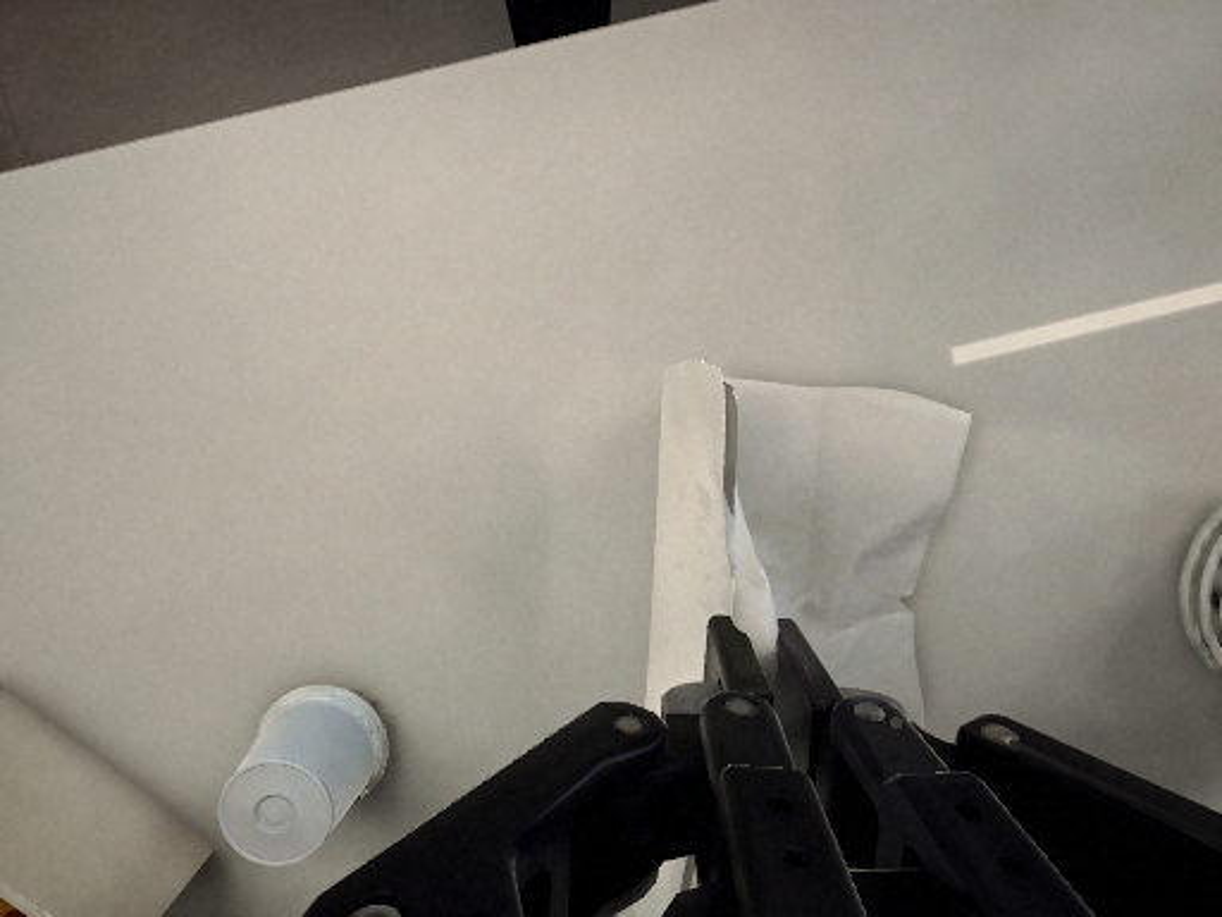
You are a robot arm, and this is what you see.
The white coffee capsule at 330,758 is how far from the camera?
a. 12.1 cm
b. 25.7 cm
b
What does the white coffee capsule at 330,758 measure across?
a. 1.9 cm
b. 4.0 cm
b
